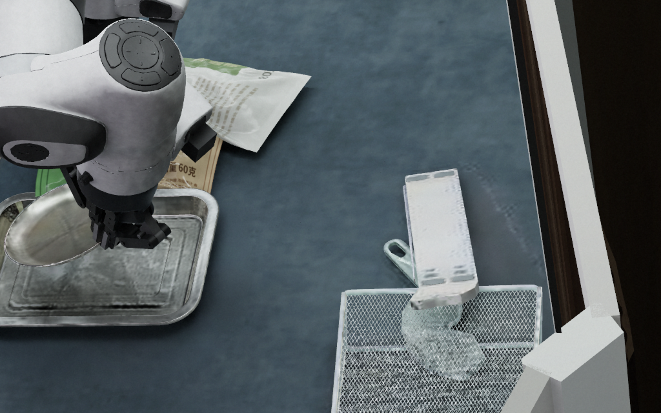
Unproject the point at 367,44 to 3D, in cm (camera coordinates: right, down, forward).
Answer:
(4.0, -17.5, 246.0)

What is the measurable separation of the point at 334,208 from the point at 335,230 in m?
0.03

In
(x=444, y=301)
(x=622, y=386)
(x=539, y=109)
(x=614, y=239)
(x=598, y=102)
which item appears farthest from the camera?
(x=444, y=301)

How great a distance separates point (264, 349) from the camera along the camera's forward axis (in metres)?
2.19

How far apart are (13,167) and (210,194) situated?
9.61 inches

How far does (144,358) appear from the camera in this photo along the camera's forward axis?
220.8cm

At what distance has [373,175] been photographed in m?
2.32

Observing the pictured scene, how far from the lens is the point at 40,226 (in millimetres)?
2261

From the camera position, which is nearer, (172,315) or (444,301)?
(444,301)

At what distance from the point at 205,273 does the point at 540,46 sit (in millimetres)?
1346

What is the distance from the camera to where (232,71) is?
2399 mm

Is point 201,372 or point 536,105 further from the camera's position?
point 201,372

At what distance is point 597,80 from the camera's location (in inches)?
59.16

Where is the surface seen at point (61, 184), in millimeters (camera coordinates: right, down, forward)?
(-278, -23, 2353)

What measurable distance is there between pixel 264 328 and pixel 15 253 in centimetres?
25.6

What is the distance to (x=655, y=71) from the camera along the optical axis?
173.7 cm

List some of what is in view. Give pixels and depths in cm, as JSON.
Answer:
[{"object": "white wire mesh basket", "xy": [343, 342], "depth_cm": 214.2}, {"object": "long white bar", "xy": [447, 275], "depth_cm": 209.2}]

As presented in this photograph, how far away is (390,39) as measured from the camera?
8.071ft
